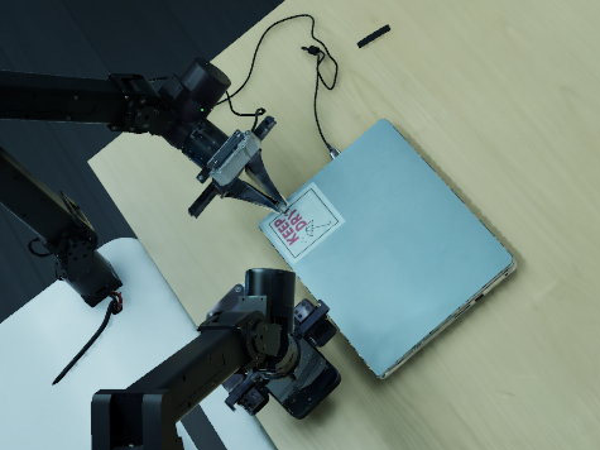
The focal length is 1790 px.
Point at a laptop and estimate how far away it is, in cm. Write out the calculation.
Position in the image: (392, 237)
Edges: (313, 296), (447, 184)
Size in pixels = sqrt((447 - 313)^2 + (296 - 184)^2) = 175 px
Actual size: about 22.7 cm
Depth = focal length * actual size / size in pixels = 1790 * 22.7 / 175 = 232.2 cm
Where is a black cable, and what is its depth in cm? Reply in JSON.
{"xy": [311, 51], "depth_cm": 256.2}
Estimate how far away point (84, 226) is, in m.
2.391
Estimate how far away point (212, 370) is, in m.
1.950
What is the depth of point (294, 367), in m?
2.171
